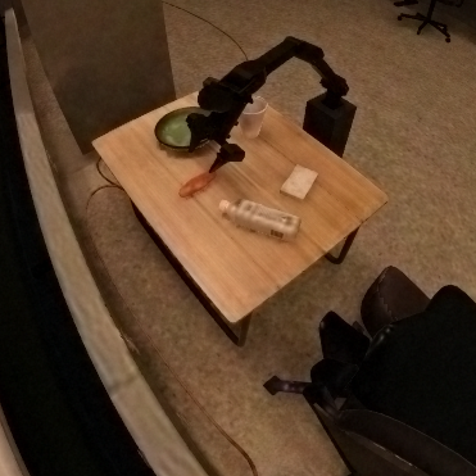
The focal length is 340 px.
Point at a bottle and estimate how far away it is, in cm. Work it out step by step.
Position in the image: (258, 216)
Edges: (225, 206), (298, 231)
Span in the image = √((298 − 225)² + (231 − 206)²) = 77 px
Actual span ≈ 19.7 cm
Distance = focal length × actual span / span in the image = 340 × 19.7 / 77 = 87.0 cm
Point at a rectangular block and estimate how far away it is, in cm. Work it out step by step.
Position in the image: (302, 187)
Edges: (288, 177), (310, 189)
Span in the image = √((310 − 288)² + (189 − 177)²) = 25 px
Actual span ≈ 7.1 cm
Distance = focal length × actual span / span in the image = 340 × 7.1 / 25 = 96.6 cm
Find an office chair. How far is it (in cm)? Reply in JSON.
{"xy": [449, 371], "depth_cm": 65.6}
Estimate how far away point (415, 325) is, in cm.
73.0
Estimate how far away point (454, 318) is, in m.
0.734
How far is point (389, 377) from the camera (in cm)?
66.1
